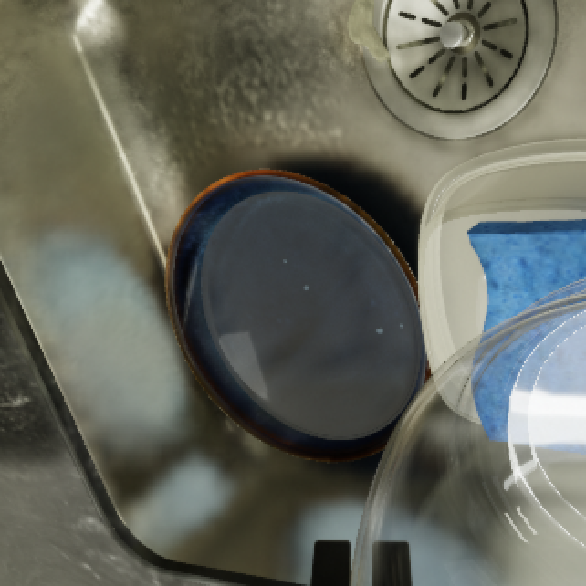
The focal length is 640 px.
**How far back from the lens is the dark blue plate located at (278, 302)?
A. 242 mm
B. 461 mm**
B.

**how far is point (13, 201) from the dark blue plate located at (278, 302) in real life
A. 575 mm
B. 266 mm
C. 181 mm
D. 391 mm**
C.

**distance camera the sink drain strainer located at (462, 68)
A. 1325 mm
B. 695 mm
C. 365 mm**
C.

